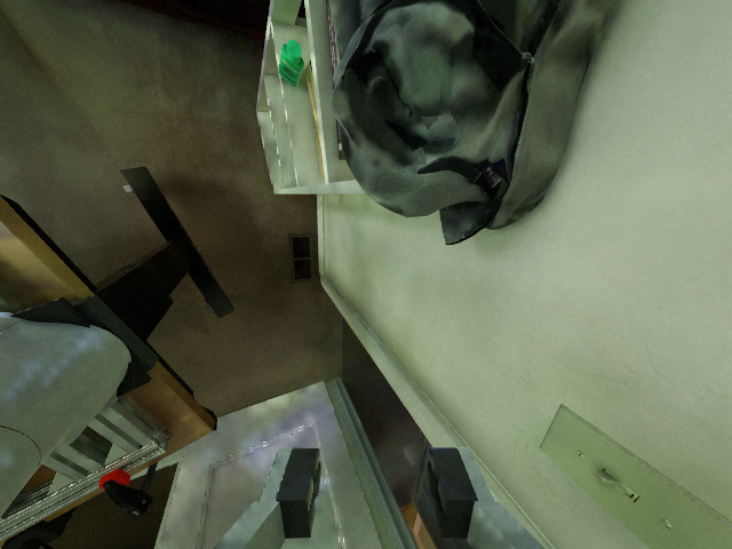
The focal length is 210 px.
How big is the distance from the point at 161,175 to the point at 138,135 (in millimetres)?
136

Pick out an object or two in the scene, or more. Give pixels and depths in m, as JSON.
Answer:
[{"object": "green shampoo bottle", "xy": [291, 57], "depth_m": 0.372}, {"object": "light switch", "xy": [702, 526], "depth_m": 0.174}]

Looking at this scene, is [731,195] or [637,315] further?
[637,315]

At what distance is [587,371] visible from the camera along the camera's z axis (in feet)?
0.763

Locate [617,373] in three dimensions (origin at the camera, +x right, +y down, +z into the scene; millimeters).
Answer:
(249, 98, 213)

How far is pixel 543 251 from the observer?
0.257m

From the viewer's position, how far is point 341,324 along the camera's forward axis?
57.37 inches

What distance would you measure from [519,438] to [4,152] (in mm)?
1540

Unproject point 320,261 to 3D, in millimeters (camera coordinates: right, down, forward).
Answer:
(-252, -73, 1195)

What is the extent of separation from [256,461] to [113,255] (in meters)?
1.136

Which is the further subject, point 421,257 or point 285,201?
point 285,201

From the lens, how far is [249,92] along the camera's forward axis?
0.881 m

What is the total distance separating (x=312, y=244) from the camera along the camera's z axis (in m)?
1.192

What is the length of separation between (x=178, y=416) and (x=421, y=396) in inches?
20.23

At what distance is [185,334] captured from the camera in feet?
3.495

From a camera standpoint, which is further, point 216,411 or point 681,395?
point 216,411

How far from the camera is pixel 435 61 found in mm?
127

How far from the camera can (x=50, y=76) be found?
0.669m
